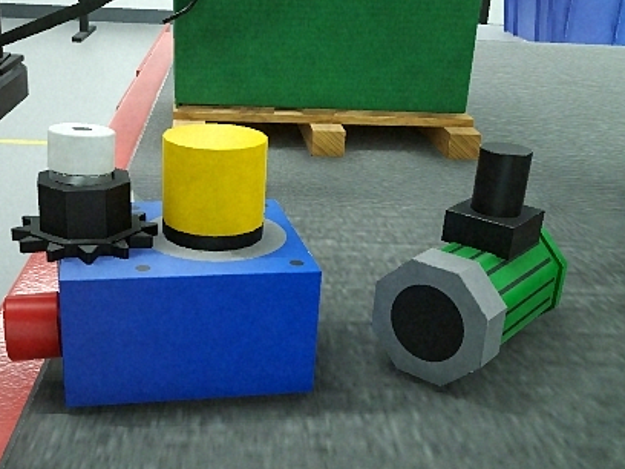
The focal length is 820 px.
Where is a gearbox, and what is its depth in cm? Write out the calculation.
Position in the image: (181, 345)
Edges: (59, 301), (319, 285)
Span in the image = √((319 - 59)² + (301 - 285)²) = 260 px
Actual span ≈ 9.8 cm
Depth = focal length × actual span / span in the image = 820 × 9.8 / 260 = 30.9 cm
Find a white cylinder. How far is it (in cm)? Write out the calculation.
Position in the image: (92, 152)
Edges: (47, 154), (114, 154)
Span in the image = 114 - 47 = 67 px
Actual span ≈ 2.5 cm
Depth = focal length × actual span / span in the image = 820 × 2.5 / 67 = 30.6 cm
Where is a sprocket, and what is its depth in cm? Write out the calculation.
Position in the image: (100, 232)
Edges: (21, 219), (145, 214)
Span in the image = √((145 - 21)² + (219 - 214)²) = 124 px
Actual span ≈ 5.1 cm
Depth = focal length × actual span / span in the image = 820 × 5.1 / 124 = 33.7 cm
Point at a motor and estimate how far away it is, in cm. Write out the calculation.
Position in the image: (431, 310)
Edges: (407, 372), (533, 207)
Span in the image = √((533 - 407)² + (372 - 207)²) = 208 px
Actual span ≈ 9.3 cm
Depth = focal length × actual span / span in the image = 820 × 9.3 / 208 = 36.7 cm
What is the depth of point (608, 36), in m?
1.642
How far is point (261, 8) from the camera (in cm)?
64.5
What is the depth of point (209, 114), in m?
0.668
